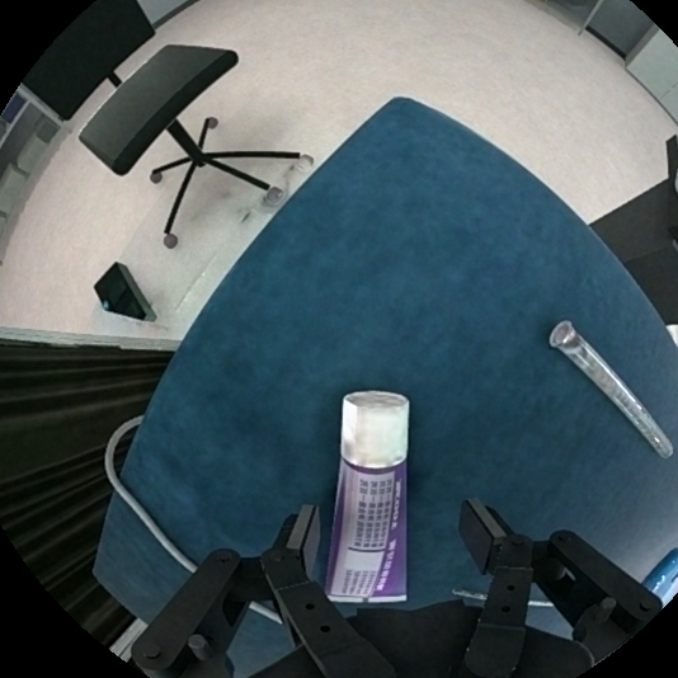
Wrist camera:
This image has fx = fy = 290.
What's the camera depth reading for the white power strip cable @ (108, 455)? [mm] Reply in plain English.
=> In camera coordinates, the white power strip cable @ (108, 455) has a depth of 172 mm.
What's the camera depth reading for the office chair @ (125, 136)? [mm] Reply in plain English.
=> In camera coordinates, the office chair @ (125, 136) has a depth of 456 mm.
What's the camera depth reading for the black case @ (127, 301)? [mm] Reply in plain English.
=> In camera coordinates, the black case @ (127, 301) has a depth of 884 mm.
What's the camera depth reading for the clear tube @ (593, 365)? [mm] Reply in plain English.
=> In camera coordinates, the clear tube @ (593, 365) has a depth of 128 mm.
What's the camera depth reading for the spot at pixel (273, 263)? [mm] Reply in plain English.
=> In camera coordinates, the spot at pixel (273, 263) has a depth of 161 mm.
